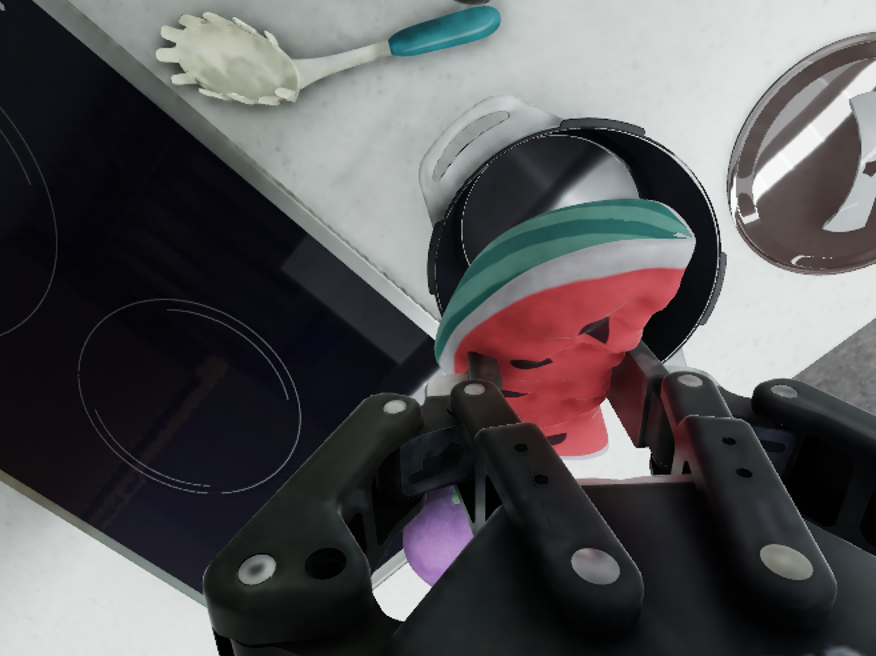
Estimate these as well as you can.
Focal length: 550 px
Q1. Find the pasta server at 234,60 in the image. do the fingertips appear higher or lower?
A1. lower

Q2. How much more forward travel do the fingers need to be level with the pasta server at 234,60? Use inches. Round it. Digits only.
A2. 6

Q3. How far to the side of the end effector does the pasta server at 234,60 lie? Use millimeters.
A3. left by 128

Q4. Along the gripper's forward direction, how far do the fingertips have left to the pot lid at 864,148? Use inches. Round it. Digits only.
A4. 4

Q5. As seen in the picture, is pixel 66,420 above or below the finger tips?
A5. below

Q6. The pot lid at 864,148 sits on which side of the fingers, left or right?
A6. right

